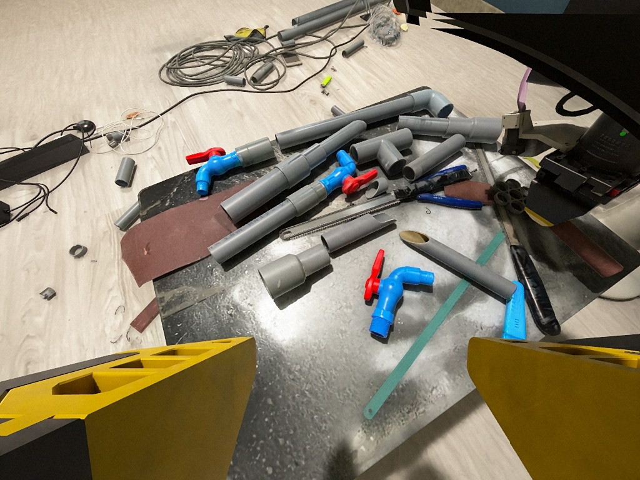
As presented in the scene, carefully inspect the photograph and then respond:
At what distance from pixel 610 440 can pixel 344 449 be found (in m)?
0.25

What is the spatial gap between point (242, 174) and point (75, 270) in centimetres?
58.9

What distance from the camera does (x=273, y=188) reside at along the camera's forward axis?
13.51 inches

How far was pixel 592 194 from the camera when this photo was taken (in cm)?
23.1

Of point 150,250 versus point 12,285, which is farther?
point 12,285

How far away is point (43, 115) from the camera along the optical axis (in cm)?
91.0

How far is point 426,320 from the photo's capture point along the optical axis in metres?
0.28

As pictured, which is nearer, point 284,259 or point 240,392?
point 240,392

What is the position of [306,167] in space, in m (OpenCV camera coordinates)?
(-0.021, -0.112, 0.359)

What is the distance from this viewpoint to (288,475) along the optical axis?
0.729ft

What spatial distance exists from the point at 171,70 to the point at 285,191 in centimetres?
112.8

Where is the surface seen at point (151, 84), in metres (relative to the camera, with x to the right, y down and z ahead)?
(-0.716, -0.660, 0.996)

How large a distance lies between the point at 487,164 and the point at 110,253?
899mm

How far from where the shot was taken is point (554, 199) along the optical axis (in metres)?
0.26

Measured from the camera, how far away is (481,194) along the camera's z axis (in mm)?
363

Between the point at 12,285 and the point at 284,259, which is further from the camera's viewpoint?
the point at 12,285

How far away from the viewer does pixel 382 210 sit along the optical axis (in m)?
0.36
